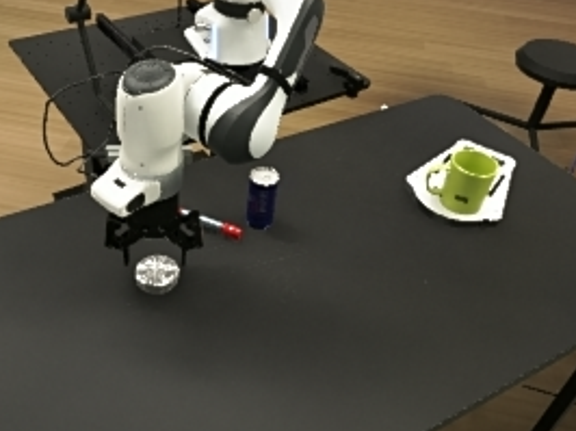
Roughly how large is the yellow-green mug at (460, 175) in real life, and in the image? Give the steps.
Real size ~ 12.2 cm
Edges: (445, 207), (474, 149)
Size in pixels = sqrt((474 - 445)**2 + (207 - 149)**2) = 65 px
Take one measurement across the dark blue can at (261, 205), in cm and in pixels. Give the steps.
Real size ~ 11.6 cm
Edges: (259, 229), (265, 167)
Size in pixels = sqrt((265 - 259)**2 + (229 - 167)**2) = 62 px
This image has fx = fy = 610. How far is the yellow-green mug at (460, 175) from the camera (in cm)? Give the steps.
Depth = focal length * real size / size in pixels = 610 * 12.2 / 65 = 114.5 cm
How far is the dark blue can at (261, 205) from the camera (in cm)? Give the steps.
Depth = focal length * real size / size in pixels = 610 * 11.6 / 62 = 114.1 cm
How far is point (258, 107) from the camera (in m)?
0.78
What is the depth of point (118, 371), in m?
0.88
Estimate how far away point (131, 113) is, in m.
0.76
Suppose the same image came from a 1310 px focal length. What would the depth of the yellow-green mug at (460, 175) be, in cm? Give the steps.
Depth = focal length * real size / size in pixels = 1310 * 12.2 / 65 = 245.9 cm
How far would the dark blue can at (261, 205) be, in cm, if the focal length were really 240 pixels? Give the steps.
Depth = focal length * real size / size in pixels = 240 * 11.6 / 62 = 44.9 cm
